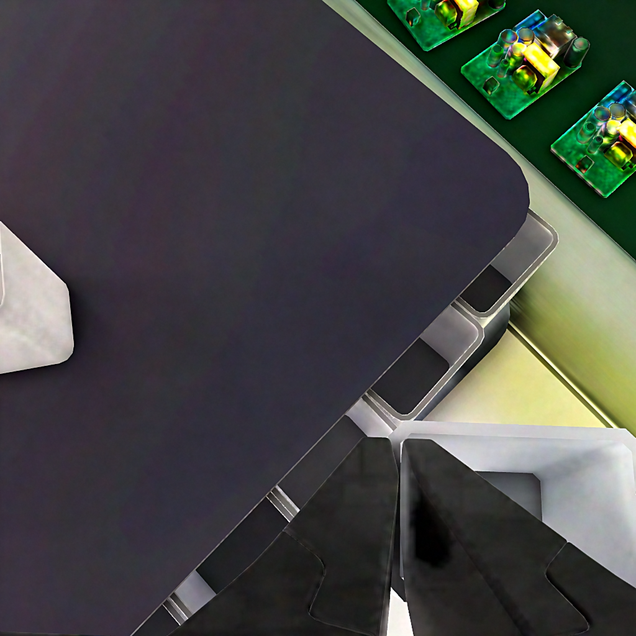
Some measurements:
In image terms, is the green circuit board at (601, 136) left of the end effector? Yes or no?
no
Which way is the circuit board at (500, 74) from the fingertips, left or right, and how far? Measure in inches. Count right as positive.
2.3
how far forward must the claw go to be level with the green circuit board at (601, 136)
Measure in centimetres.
20.4
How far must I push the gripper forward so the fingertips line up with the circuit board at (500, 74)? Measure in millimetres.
226
